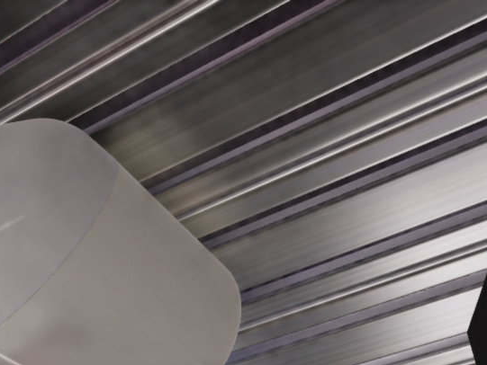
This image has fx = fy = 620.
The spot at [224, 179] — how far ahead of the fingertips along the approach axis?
The spot at [224, 179] is 15.5 centimetres ahead.
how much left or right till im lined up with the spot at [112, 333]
Probably 4.7 centimetres left.
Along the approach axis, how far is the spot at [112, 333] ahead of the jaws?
Roughly 6.8 centimetres.
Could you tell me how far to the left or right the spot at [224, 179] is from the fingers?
Approximately 1.0 centimetres left.
